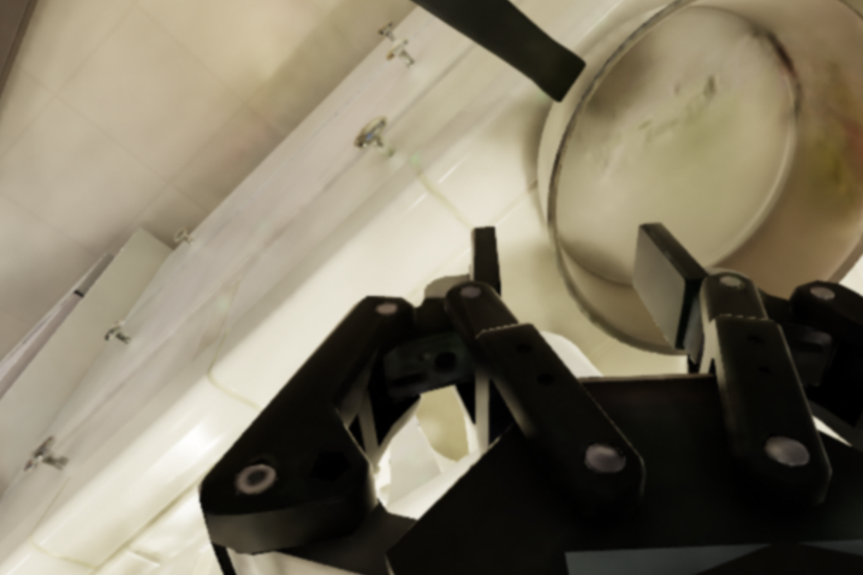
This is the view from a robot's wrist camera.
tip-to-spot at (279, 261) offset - 16.9 centimetres left, then 10.8 centimetres down, then 21.6 centimetres forward
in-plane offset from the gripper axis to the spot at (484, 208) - 2.1 centimetres left, then 2.7 centimetres down
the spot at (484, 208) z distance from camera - 27.6 centimetres
